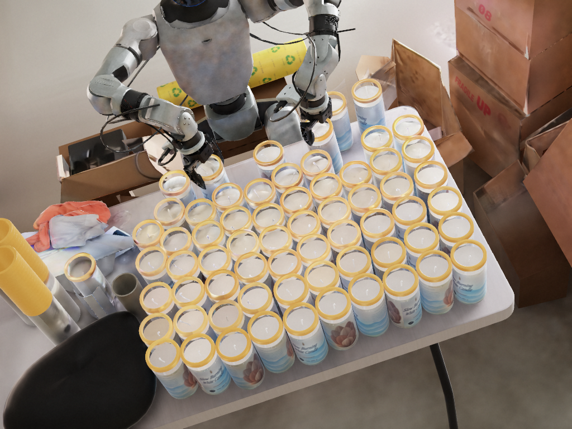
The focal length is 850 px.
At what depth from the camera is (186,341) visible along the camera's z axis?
5.418 feet

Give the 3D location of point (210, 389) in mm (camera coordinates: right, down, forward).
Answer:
(-152, 351, 1709)

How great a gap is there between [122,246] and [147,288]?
0.751ft

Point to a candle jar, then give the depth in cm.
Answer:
(466, 256), 167.3 cm

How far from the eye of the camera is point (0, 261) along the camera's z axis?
1.66 metres

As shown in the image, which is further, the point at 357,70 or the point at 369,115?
the point at 357,70

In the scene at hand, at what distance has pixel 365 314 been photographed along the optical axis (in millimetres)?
1663

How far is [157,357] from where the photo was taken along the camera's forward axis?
1.67 metres

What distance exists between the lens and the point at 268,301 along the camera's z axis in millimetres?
1669

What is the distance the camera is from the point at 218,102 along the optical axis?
2122 millimetres

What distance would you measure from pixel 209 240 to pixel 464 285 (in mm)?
540

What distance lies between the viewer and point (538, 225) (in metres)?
2.43

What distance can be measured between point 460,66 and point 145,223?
1201mm

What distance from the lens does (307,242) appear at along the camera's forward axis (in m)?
1.77

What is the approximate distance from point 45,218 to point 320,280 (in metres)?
0.74

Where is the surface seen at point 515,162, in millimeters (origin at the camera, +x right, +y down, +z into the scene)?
(685, -156, 2548)

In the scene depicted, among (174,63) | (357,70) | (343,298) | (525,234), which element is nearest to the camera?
(343,298)

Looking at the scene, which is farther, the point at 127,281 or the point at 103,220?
the point at 103,220
